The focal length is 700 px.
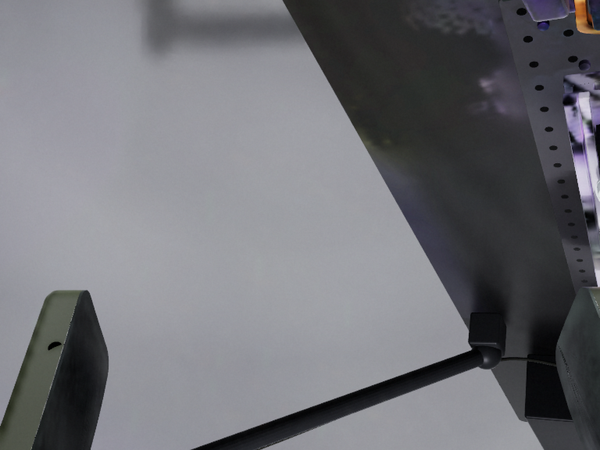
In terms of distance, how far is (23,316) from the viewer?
1.248 meters

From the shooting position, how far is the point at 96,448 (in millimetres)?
1220

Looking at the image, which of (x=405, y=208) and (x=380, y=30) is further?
(x=405, y=208)

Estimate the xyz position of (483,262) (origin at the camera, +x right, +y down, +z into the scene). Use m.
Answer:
(0.210, 0.042, 0.793)

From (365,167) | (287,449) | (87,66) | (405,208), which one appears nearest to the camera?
(405,208)

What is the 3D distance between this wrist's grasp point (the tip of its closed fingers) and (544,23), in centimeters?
36.3

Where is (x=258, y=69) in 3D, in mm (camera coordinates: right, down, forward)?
(-99, -371, 1654)

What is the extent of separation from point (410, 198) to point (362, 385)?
33.56 inches

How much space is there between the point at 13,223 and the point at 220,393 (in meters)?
0.506

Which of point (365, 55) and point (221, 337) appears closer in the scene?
point (365, 55)

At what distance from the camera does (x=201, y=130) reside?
153.3cm

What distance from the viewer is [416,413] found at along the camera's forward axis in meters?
1.496

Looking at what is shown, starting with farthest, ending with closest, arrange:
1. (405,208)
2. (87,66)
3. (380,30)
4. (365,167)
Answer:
(365,167)
(87,66)
(405,208)
(380,30)

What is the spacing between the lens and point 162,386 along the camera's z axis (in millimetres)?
1302

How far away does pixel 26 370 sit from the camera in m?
0.107

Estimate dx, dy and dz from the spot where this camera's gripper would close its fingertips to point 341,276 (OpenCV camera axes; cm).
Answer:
(8.4, 10.6, 140.4)

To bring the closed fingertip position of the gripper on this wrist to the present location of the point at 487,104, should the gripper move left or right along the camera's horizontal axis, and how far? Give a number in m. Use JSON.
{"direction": "right", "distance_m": 0.142}

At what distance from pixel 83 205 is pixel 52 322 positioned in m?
1.310

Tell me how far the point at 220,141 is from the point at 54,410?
4.788ft

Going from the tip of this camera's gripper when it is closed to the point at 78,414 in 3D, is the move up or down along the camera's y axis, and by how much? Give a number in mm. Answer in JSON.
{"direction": "down", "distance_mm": 22}

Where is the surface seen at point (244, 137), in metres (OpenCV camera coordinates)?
(-0.126, -0.198, 1.570)

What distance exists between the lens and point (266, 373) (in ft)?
4.572

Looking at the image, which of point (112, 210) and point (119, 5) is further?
point (119, 5)

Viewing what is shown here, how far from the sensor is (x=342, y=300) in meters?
1.523

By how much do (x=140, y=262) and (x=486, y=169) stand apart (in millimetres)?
893

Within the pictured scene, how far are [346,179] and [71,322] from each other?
154.1cm

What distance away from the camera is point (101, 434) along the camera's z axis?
1230 mm
